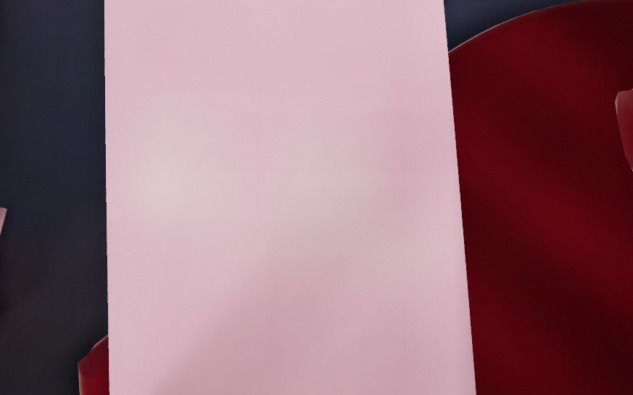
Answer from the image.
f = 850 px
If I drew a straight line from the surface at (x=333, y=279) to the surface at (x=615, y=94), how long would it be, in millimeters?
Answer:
Best guess: 76 millimeters.
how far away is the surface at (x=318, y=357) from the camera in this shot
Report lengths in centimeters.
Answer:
Approximately 11.3 centimeters.
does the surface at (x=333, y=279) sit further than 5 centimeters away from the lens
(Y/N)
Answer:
Y
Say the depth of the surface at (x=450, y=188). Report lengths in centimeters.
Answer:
Approximately 11.7 centimeters.
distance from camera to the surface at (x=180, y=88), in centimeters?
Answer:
About 11.9 centimeters from the camera.
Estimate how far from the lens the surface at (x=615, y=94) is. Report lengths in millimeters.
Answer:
Around 159 millimeters.
